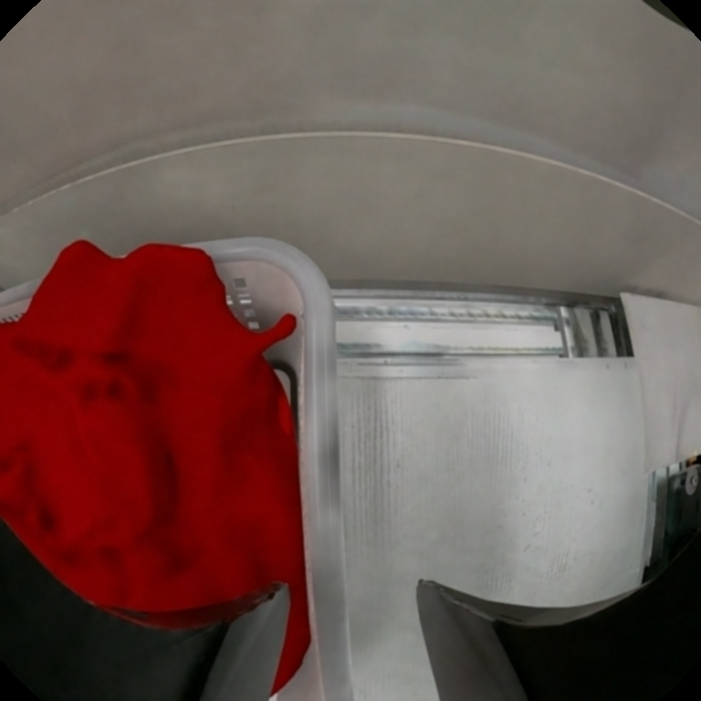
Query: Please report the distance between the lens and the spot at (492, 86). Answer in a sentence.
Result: The camera is separated from the spot at (492, 86) by 11.4 centimeters.
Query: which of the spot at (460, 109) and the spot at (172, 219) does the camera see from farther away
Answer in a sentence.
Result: Between the spot at (460, 109) and the spot at (172, 219), the object deeper in the scene is the spot at (172, 219).
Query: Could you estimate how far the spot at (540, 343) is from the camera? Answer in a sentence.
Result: The camera sees the spot at (540, 343) at a depth of 25.6 centimeters.
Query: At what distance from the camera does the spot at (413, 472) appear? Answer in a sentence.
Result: Measured from the camera, the spot at (413, 472) is 21.4 centimeters away.
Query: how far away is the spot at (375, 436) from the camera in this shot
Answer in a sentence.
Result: From the look of it, the spot at (375, 436) is 22.2 centimeters from the camera.
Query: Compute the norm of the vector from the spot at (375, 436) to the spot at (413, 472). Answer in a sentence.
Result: The estimated distance from the spot at (413, 472) to the spot at (375, 436) is 3.8 centimeters.
